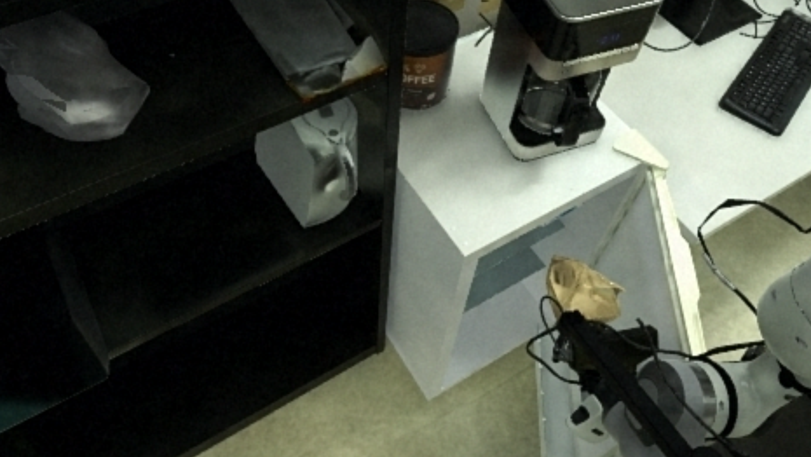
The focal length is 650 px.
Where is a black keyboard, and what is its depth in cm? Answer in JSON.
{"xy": [776, 67], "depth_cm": 162.4}
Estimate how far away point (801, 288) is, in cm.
64.3
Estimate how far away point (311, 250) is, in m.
1.28
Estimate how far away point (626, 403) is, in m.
0.70
